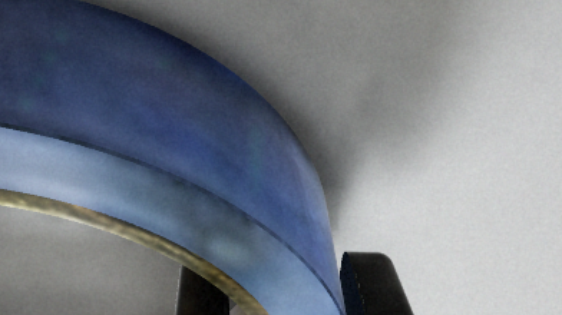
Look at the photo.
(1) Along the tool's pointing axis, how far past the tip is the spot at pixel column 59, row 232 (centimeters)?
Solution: 1.0 cm
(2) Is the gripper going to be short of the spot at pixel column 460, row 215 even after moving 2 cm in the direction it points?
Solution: no
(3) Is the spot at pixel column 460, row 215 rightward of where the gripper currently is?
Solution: yes
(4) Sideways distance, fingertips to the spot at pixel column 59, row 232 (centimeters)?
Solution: left by 3.7 cm
